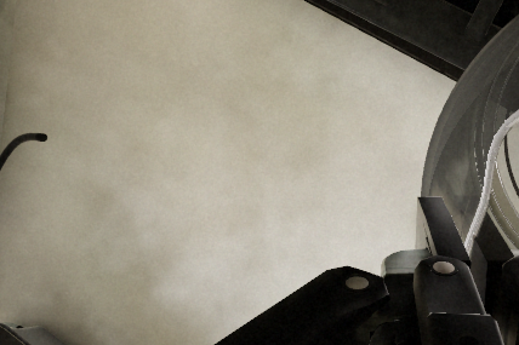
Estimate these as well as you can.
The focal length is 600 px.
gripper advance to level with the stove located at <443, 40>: 15.0 centimetres
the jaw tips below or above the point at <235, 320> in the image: Above
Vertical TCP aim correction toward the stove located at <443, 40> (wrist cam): Up
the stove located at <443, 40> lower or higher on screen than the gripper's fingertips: Higher
